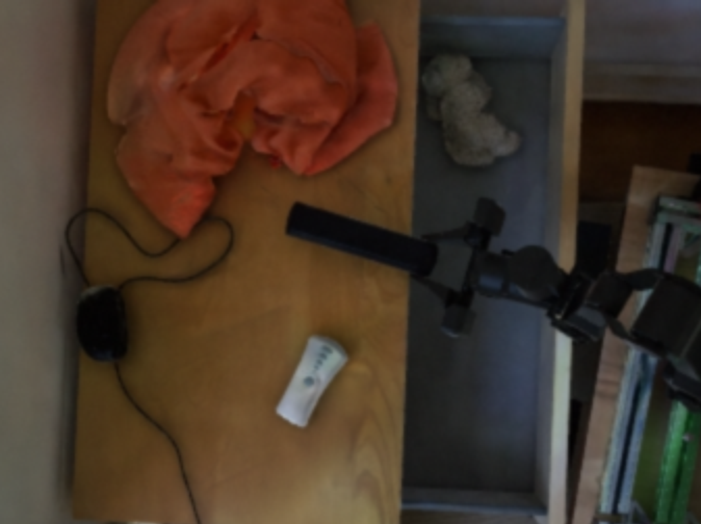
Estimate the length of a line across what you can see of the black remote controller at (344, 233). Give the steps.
Real span ≈ 21.3 cm
Endpoints: (287, 216), (436, 262)
Span in pixels = √((436 - 287)² + (262 - 216)²) = 156 px
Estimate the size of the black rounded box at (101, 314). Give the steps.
Real span ≈ 10.8 cm
Endpoints: (101, 285), (101, 361)
Span in pixels = 361 - 285 = 76 px
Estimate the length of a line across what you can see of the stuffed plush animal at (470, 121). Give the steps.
Real span ≈ 19.1 cm
Endpoints: (432, 60), (495, 161)
Span in pixels = √((495 - 432)² + (161 - 60)²) = 119 px
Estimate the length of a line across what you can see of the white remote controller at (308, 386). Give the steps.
Real span ≈ 12.8 cm
Endpoints: (291, 421), (332, 340)
Span in pixels = √((332 - 291)² + (421 - 340)²) = 91 px
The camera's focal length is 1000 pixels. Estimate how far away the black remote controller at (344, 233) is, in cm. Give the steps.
Depth = focal length × real span / span in pixels = 1000 × 21.3 / 156 = 136.5 cm
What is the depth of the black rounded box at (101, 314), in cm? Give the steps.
Depth = focal length × real span / span in pixels = 1000 × 10.8 / 76 = 142.1 cm
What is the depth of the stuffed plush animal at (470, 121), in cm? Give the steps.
Depth = focal length × real span / span in pixels = 1000 × 19.1 / 119 = 160.5 cm
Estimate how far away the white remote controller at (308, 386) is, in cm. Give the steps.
Depth = focal length × real span / span in pixels = 1000 × 12.8 / 91 = 140.7 cm
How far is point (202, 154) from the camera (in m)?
1.39
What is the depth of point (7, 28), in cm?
124.1
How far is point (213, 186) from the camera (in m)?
1.44
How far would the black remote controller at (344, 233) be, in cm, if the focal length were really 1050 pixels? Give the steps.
Depth = focal length × real span / span in pixels = 1050 × 21.3 / 156 = 143.4 cm
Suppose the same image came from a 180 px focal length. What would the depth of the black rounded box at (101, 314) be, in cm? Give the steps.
Depth = focal length × real span / span in pixels = 180 × 10.8 / 76 = 25.6 cm
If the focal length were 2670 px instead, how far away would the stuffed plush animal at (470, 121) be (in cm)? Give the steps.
Depth = focal length × real span / span in pixels = 2670 × 19.1 / 119 = 428.5 cm
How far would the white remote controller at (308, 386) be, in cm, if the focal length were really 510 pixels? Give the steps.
Depth = focal length × real span / span in pixels = 510 × 12.8 / 91 = 71.7 cm
